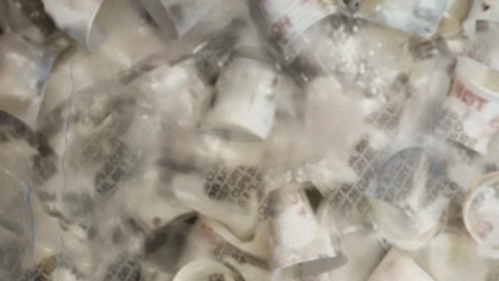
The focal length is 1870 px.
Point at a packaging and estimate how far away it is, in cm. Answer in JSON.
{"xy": [91, 247], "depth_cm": 125.9}
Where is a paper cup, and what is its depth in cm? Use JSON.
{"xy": [478, 114], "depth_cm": 127.7}
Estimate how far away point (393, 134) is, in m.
1.278
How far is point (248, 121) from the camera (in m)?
1.280
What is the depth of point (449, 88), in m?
1.295
